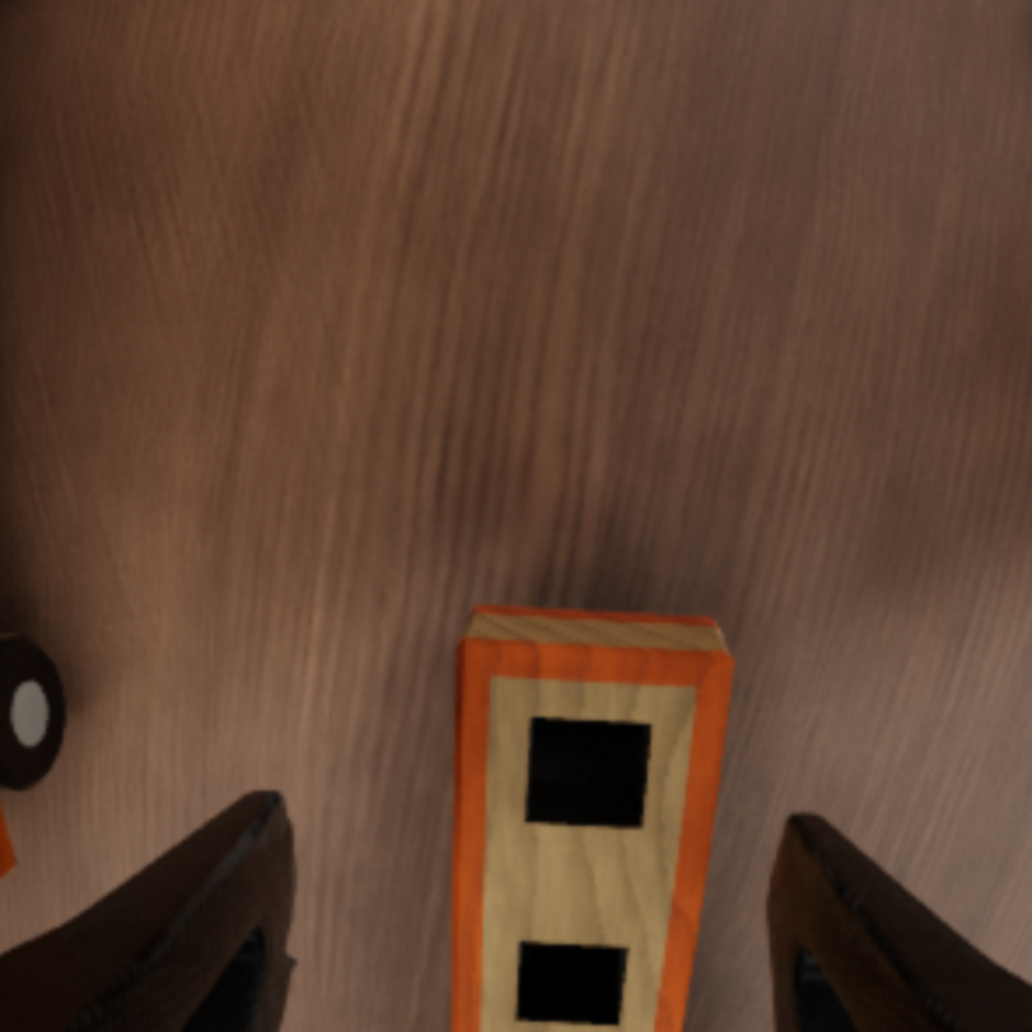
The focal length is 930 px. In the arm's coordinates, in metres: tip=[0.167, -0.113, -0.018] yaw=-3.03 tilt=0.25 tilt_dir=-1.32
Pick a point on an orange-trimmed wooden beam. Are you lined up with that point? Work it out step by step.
Orange-trimmed wooden beam: at (596, 760)
Where the gripper would land: (542, 769)
Offset right in the picture ≈ 0.007 m
Offset up in the picture ≈ 0.002 m
Picture right, in the arm's axes = (cos(yaw), sin(yaw)) = (cos(-3.03), sin(-3.03)) = (-0.994, -0.111)
Picture up, in the arm's axes = (-sin(yaw), cos(yaw)) = (0.111, -0.994)
Move = offset right * picture right + offset up * picture up = 0.007 * (-0.994, -0.111) + 0.002 * (0.111, -0.994) = (-0.007, -0.003) m
Target = tip + move = (0.167, -0.113) + (-0.007, -0.003) = (0.160, -0.116) m
Distance to move = sqrt((-0.007)^2 + (-0.003)^2) = 0.008 m
Lined up (within 0.02 m)? 0.008 < 0.02, so yes
